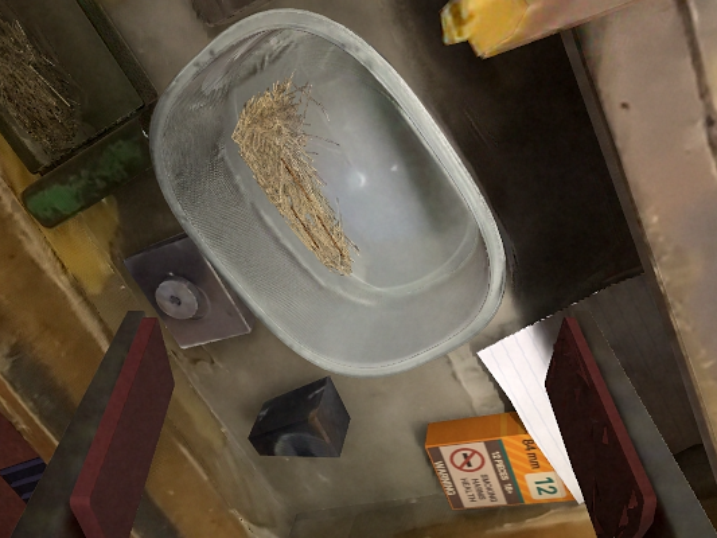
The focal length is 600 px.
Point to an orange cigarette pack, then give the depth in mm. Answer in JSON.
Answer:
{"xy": [486, 455], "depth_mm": 331}

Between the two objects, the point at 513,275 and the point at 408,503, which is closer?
the point at 513,275

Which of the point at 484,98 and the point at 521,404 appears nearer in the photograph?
the point at 484,98

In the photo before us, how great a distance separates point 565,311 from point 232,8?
20.6 cm

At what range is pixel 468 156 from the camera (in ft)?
0.892

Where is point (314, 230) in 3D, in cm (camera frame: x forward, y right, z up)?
(29.5, -2.2, 1.9)

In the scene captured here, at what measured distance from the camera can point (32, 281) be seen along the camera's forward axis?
30.4 centimetres

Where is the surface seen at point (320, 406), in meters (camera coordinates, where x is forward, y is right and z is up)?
(0.333, -0.021, -0.077)

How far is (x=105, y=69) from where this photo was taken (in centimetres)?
28.9

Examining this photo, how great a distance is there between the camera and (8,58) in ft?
0.955

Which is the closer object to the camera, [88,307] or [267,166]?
[267,166]

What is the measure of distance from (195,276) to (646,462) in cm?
26.8

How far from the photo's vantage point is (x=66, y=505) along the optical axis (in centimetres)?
9.0

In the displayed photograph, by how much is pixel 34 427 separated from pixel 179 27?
0.203 meters

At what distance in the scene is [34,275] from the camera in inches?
12.02

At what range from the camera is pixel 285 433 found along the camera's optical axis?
13.27 inches

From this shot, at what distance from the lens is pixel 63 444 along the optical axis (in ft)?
0.320

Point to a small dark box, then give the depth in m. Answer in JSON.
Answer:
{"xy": [288, 425], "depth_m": 0.335}

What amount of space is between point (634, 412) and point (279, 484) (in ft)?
1.133

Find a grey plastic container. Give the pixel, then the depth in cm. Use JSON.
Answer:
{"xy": [433, 210], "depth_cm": 28.6}

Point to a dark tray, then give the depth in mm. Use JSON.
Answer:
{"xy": [108, 100], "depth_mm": 296}
